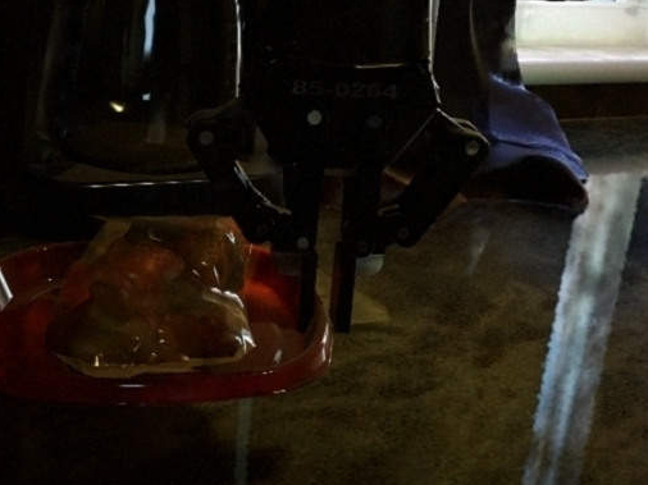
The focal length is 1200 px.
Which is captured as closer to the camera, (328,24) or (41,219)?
(328,24)

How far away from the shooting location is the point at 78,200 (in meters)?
0.820

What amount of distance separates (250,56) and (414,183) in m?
0.391

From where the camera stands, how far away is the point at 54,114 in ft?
2.565

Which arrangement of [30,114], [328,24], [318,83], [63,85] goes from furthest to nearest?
[30,114]
[63,85]
[318,83]
[328,24]

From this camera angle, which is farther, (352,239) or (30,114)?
(30,114)

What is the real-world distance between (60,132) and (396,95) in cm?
34.5

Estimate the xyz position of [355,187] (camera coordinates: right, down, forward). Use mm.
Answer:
(13, -23, 511)

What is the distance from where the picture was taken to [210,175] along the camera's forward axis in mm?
505

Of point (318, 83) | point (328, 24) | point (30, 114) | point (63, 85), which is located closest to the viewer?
point (328, 24)

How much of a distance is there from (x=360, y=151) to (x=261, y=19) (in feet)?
0.223

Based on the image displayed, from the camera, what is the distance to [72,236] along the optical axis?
2.710 ft

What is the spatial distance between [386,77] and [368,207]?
0.186ft

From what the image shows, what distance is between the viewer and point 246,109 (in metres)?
0.506

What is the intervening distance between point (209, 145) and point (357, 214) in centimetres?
7.1

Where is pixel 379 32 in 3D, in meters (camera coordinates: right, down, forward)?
(0.022, -0.082, 0.470)

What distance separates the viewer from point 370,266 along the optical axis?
53.5cm

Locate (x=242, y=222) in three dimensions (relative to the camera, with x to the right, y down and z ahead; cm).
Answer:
(-3.5, -0.9, 51.4)

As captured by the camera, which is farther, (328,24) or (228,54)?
(228,54)

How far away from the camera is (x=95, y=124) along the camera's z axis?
821mm

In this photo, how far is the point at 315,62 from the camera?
1.567 ft

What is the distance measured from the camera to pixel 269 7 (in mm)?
483

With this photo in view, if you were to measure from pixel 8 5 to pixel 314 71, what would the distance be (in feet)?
1.398
